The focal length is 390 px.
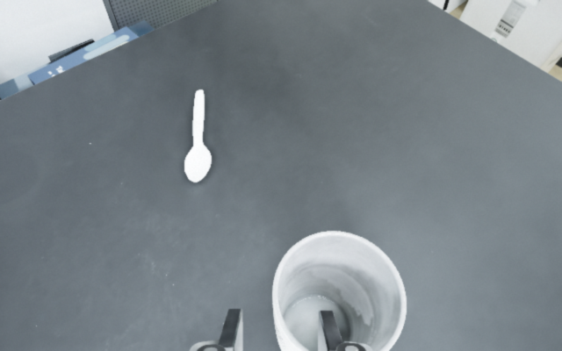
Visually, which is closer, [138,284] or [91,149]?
[138,284]

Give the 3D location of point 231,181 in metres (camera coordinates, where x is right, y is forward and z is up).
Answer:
(-0.055, 0.432, -0.006)

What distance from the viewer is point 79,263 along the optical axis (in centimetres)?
37.3

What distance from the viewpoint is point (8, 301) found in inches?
13.85

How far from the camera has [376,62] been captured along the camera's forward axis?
548mm

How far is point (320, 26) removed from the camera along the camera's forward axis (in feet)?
1.913

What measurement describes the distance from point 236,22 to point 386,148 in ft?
0.975

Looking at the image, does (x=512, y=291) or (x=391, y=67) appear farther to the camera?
(x=391, y=67)

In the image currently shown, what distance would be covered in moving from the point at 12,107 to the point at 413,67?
1.715 feet

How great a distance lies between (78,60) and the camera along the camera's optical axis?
82.0cm

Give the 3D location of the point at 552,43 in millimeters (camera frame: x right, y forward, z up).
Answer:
(867, 1235, 421)

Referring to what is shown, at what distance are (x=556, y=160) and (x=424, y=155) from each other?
0.164 meters

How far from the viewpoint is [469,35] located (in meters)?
0.591

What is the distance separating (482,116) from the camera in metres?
0.504

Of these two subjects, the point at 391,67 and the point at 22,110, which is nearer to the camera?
the point at 22,110

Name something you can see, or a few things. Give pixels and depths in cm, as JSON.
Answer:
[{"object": "white spoon", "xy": [199, 154], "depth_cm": 44.4}]

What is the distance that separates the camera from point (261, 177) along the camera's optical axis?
1.431 ft

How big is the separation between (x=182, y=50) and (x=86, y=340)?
0.378 m
